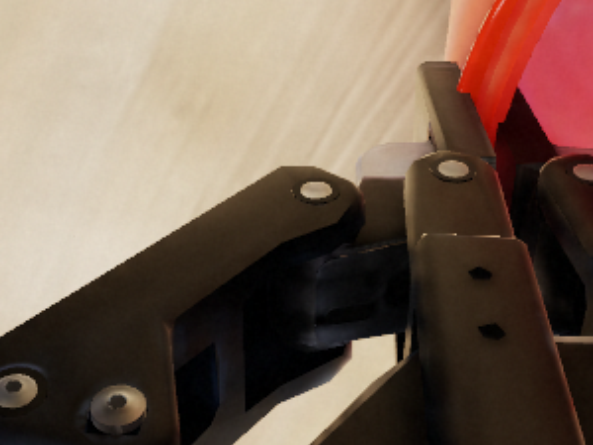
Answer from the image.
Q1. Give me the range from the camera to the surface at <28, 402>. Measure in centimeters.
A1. The depth is 9 centimeters.

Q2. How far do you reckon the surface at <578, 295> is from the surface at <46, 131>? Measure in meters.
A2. That's roughly 0.14 meters.

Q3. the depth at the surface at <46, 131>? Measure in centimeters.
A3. Maybe 22 centimeters.

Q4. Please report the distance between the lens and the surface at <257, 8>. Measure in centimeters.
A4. 21 centimeters or so.

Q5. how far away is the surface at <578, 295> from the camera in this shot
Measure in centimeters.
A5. Its depth is about 13 centimeters.

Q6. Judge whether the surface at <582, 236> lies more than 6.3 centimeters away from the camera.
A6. Yep

